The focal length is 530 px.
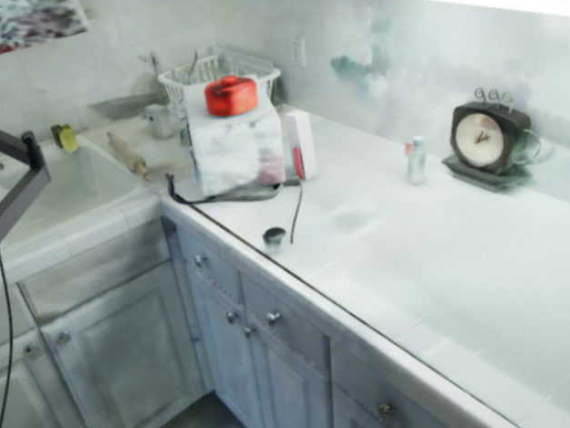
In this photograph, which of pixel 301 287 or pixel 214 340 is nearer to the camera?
pixel 301 287

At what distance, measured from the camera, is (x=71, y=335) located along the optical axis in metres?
1.33

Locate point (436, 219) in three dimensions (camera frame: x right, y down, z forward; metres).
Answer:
(0.334, 0.014, 1.182)

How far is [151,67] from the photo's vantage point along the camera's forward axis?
1.89 metres

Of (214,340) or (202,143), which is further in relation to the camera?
(214,340)

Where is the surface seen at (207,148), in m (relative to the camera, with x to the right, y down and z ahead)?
(-0.184, -0.154, 1.243)

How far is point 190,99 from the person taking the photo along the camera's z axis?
1.42 meters

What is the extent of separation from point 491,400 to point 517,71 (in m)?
0.73

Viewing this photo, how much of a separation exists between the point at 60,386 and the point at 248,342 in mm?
532

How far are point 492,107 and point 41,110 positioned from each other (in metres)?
1.35

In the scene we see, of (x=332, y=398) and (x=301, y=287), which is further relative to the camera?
(x=332, y=398)

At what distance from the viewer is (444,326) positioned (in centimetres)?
90.9

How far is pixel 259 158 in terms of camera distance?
1286 mm

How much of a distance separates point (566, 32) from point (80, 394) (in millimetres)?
1448

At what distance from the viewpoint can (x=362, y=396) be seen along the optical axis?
100.2 centimetres

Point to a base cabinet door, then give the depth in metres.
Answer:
(115,356), 1.456 metres

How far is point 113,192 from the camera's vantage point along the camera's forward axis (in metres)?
1.65

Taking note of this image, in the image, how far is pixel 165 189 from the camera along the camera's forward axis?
1.40 metres
